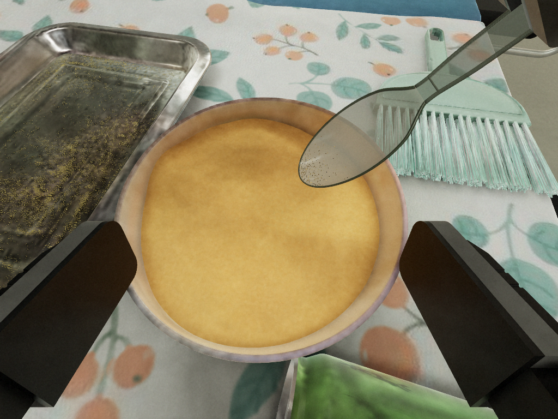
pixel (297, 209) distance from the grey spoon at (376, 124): 50 mm
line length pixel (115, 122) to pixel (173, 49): 88 mm
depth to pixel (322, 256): 105 mm
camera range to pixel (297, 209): 117 mm
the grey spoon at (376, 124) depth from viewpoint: 89 mm
